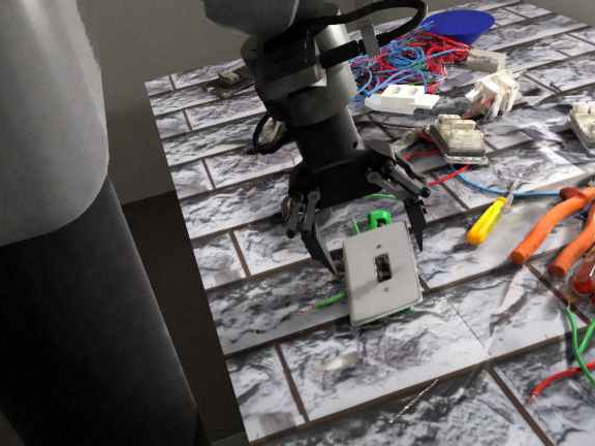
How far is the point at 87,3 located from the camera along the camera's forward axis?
1683mm

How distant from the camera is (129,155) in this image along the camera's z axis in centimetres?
200.3

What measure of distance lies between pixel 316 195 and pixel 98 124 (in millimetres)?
248

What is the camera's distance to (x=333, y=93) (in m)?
0.392

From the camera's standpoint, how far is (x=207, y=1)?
0.342 meters

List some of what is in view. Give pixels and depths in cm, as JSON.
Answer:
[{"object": "white switch module", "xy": [486, 88], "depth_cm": 74.1}, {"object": "dark red screwdriver", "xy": [585, 280], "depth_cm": 49.5}, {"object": "white cover plate", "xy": [373, 304], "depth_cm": 50.7}, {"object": "yellow screwdriver", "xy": [496, 214], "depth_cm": 58.7}, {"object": "beige box", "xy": [474, 56], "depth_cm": 89.1}, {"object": "orange handled pliers", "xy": [571, 252], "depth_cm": 52.9}]

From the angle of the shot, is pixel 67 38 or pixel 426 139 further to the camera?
pixel 426 139

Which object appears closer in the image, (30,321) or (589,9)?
(30,321)

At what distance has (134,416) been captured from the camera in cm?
37.9

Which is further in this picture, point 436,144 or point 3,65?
point 436,144

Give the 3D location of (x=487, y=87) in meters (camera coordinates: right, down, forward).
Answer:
(0.247, -0.177, 0.738)

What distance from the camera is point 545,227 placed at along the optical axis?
563mm

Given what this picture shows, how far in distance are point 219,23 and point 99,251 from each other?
167 mm

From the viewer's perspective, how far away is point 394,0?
1.149 feet

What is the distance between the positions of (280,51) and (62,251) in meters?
0.186

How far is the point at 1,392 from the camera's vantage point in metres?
0.334

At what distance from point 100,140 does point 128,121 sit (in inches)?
70.71

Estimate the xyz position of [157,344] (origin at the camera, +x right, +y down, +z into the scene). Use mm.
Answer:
(-100, 86, 389)
